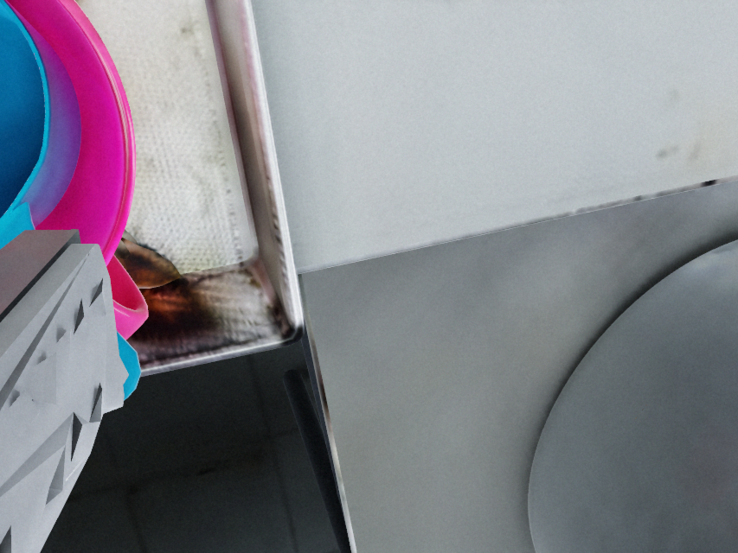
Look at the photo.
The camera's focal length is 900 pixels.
- What's the distance between the spot at pixel (520, 253) and the spot at pixel (517, 298) in centimeters? Just the number.
= 2.9
- Which one is more distant from the lens: the spot at pixel (620, 526) or the spot at pixel (722, 210)?
= spot at pixel (722, 210)
- Is the spot at pixel (520, 253) more remote from the camera than the spot at pixel (626, 22)? True or false?
= True.
- Please report the distance between the lens and the spot at pixel (412, 142). Use centimeters. Just the number.
= 34.1
- What is the Euclidean distance between the spot at pixel (412, 142) and the spot at pixel (400, 272) in centimeters? Just the number.
= 18.1
- Give me the range from the camera to the spot at pixel (517, 298). Use centimeters. Just the number.
= 53.9
- Give the 3D distance separating the spot at pixel (620, 526) and the spot at pixel (626, 22). Use centimeters. Just the number.
= 25.9
- the camera and the spot at pixel (400, 272) less than 27 centimetres apart? True or false?
= False.
